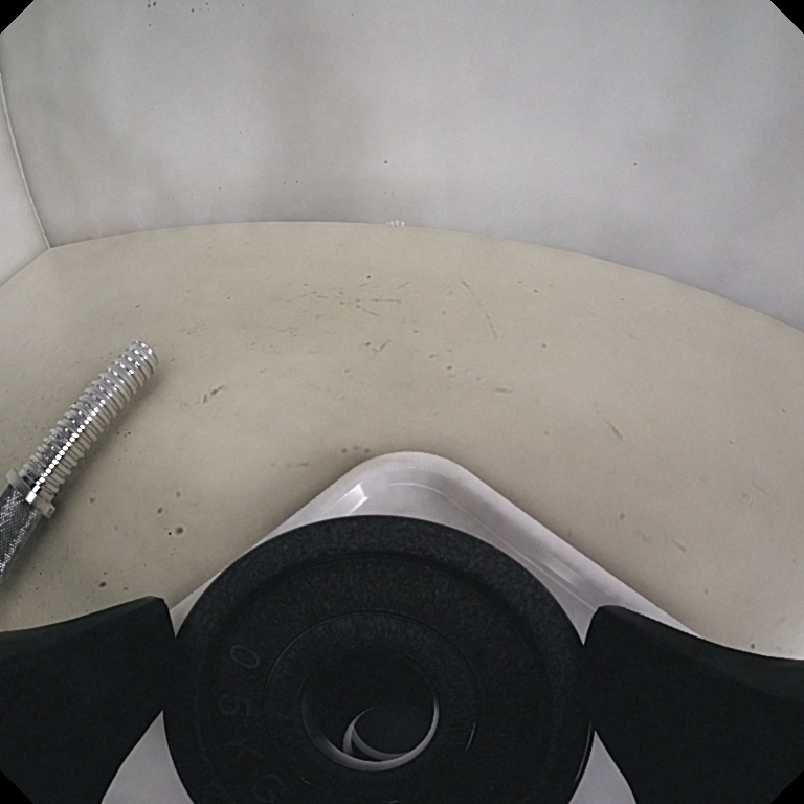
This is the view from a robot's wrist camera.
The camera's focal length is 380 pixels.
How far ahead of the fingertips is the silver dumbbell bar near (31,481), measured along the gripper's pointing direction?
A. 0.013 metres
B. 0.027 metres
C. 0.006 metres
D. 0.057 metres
D
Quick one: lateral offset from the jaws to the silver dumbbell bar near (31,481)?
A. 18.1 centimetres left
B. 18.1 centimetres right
A
